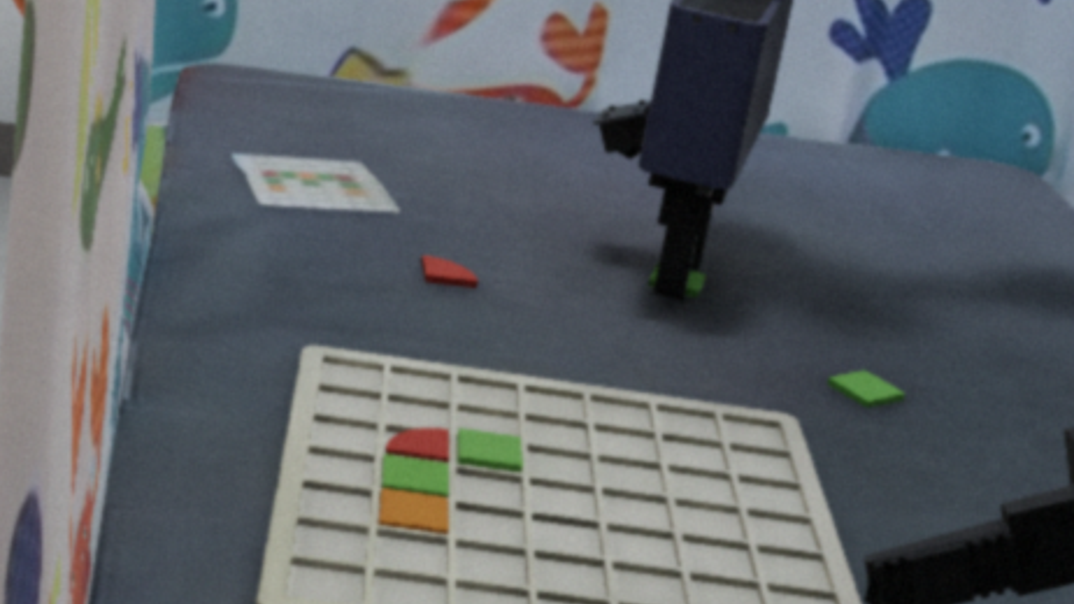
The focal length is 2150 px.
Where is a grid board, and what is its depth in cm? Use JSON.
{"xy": [684, 595], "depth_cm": 80.1}
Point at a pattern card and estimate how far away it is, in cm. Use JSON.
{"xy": [298, 173], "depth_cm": 118.4}
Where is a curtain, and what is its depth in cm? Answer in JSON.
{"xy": [73, 24], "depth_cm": 45.4}
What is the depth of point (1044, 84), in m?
1.43
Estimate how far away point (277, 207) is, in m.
1.13
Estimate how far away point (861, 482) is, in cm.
93.1
